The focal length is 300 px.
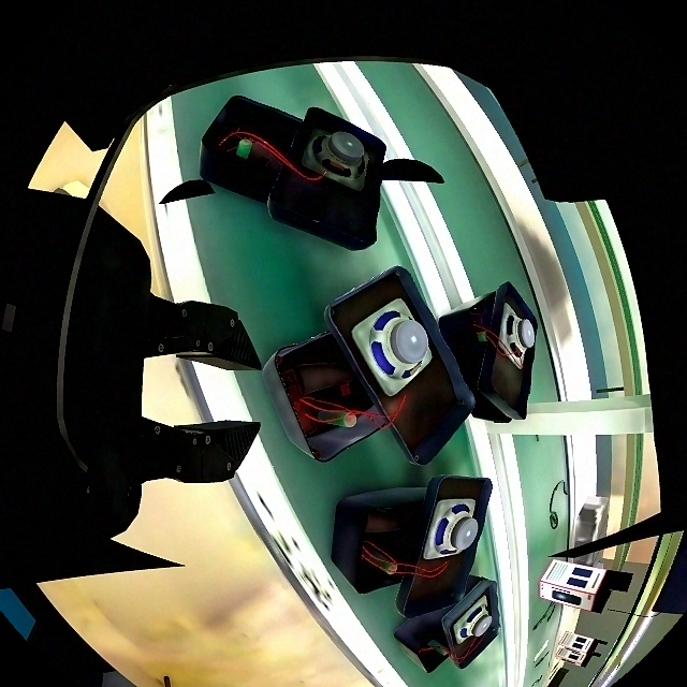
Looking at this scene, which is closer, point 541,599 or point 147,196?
point 147,196

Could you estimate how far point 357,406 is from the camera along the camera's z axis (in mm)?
451

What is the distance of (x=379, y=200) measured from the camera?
0.387 metres

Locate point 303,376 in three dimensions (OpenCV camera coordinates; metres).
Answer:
(-0.052, 0.043, 0.386)

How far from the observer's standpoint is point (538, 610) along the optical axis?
2.380 ft

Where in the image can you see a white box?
(567, 579)

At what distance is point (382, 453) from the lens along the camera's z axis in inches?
18.25

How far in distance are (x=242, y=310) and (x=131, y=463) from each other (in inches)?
13.70

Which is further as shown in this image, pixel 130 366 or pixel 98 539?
pixel 130 366

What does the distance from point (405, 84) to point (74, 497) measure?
1.172 metres

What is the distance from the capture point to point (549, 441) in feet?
2.544

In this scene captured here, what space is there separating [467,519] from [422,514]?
0.232 ft

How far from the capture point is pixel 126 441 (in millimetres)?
60

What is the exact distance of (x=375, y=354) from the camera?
354 mm

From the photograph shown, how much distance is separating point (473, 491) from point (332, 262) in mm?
445

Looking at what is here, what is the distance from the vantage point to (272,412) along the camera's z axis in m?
0.389

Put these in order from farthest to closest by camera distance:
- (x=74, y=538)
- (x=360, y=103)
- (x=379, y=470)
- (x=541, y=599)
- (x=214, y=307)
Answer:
1. (x=541, y=599)
2. (x=360, y=103)
3. (x=379, y=470)
4. (x=214, y=307)
5. (x=74, y=538)

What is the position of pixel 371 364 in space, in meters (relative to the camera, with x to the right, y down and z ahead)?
(0.034, 0.025, 0.352)
